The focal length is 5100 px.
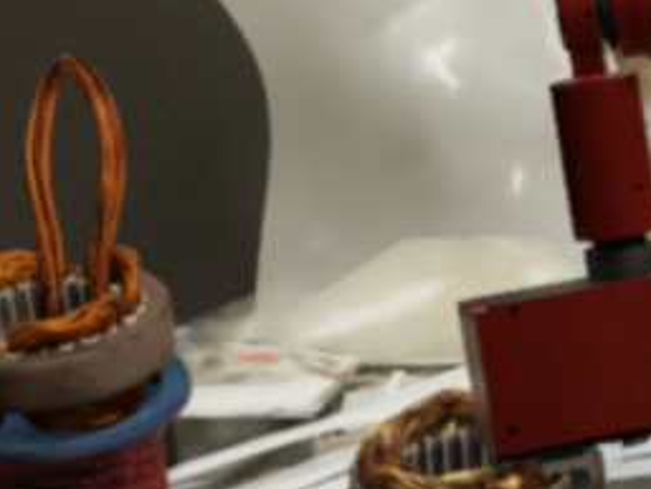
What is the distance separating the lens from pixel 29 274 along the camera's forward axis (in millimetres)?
2740

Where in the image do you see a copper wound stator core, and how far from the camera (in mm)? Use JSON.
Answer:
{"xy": [56, 353], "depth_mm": 2645}

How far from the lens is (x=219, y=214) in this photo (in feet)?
10.881

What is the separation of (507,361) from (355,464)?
246mm

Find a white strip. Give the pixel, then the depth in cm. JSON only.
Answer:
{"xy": [249, 447], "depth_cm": 279.0}

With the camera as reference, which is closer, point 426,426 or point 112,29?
point 426,426

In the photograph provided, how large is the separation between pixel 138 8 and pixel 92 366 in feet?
2.300

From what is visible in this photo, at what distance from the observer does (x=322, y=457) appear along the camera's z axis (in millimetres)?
2809

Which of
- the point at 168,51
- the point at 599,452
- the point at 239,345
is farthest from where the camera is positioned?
the point at 168,51

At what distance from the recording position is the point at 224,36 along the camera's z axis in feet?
10.647

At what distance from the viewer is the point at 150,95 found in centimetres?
333.2

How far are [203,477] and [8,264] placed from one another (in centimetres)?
18.3

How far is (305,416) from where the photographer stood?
9.159 feet

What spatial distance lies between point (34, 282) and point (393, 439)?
8.36 inches

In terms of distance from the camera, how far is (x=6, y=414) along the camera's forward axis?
8.696 ft

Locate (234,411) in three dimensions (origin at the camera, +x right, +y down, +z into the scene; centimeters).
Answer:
(-5.0, 9.2, 279.9)

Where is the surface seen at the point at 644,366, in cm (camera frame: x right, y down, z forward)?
(15.6, 6.0, 249.7)

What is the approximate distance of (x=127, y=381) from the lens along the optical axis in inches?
104.60

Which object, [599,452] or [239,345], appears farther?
[239,345]
